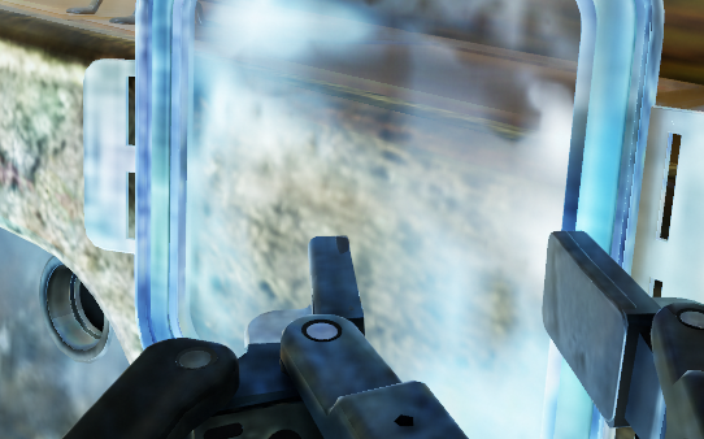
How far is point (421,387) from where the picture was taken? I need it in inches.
about 3.9 inches
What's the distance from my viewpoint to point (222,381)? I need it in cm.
about 11.0 centimeters
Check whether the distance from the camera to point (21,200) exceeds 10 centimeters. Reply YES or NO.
YES
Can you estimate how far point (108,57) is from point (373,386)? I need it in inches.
about 9.5 inches
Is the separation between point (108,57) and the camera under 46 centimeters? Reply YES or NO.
YES
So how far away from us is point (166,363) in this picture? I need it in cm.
about 11.2 centimeters
